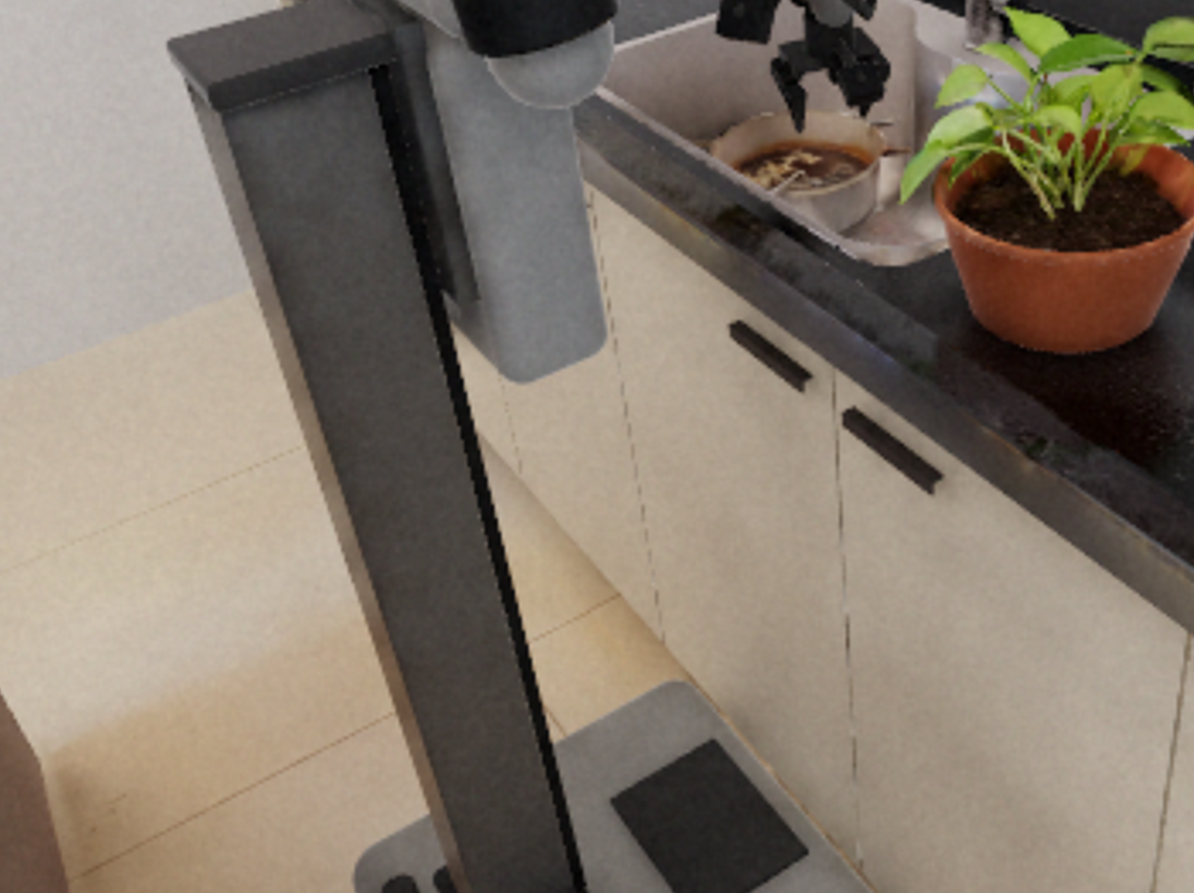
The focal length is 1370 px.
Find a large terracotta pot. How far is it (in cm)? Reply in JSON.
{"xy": [1059, 277], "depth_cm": 102.5}
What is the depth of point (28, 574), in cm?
233.0
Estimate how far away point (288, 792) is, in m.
1.91
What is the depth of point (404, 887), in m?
1.51
